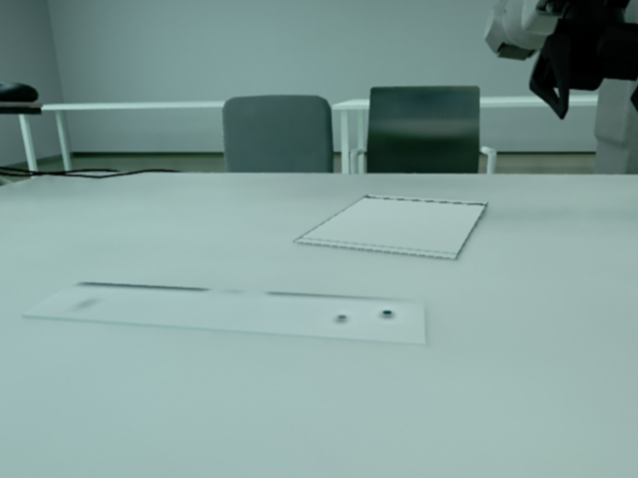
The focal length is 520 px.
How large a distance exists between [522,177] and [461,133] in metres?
1.353

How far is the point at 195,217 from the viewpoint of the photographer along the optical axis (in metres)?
0.671

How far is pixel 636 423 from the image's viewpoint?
25.0 centimetres

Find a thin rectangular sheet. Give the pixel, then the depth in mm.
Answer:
[406, 227], 588 mm

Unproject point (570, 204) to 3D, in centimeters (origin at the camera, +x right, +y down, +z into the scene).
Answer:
(33.3, -4.6, 67.6)

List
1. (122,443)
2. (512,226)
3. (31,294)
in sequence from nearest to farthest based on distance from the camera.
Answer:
(122,443) < (31,294) < (512,226)

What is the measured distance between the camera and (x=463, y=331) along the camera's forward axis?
347 mm

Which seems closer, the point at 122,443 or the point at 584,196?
the point at 122,443

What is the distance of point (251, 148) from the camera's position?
2088 mm

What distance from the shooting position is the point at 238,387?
11.52 inches

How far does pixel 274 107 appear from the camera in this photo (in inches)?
79.58

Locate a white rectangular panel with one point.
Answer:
[109, 301]

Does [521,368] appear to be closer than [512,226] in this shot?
Yes

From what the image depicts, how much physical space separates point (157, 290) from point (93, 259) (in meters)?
0.132

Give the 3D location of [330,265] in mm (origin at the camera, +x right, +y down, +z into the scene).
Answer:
(11, 24, 481)

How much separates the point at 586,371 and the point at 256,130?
6.178 ft

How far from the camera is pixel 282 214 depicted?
0.671m

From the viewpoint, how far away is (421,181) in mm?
858

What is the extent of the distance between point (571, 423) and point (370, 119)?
2.046 m
